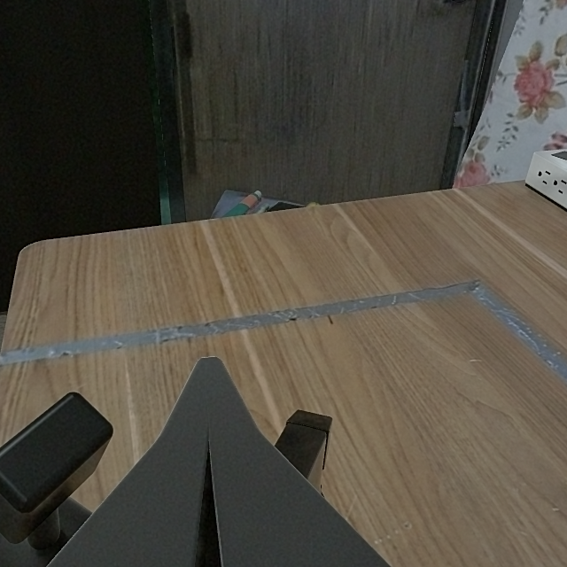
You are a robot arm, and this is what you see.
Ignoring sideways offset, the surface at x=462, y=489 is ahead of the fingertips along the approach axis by 0.138 m.
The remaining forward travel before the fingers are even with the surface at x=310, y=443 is 0.038 m.
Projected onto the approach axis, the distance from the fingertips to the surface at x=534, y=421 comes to 0.193 m.
